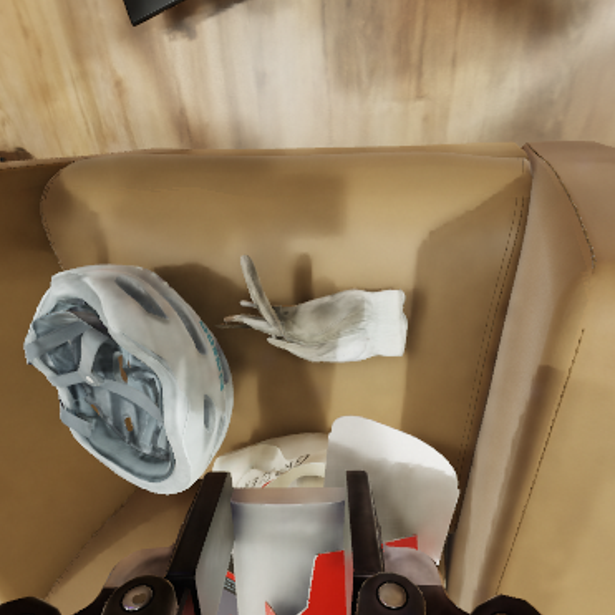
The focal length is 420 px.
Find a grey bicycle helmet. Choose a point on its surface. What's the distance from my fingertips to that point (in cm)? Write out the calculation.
Where the fingertips would meet: at (288, 499), depth ≈ 12.2 cm
Grey bicycle helmet: at (163, 350), depth ≈ 37.3 cm
Ahead = object depth - fingertip depth = 37.3 - 12.2 = 25.1 cm
Right of the fingertips ≈ -13.2 cm
Down from the fingertips ≈ -5.3 cm
Straight-line distance = √(ahead² + right² + down²) = √(25.1² + (-13.2)² + (-5.3)²) = 28.9 cm
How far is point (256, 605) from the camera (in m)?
0.128
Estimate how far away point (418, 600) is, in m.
0.074
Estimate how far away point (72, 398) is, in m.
0.479
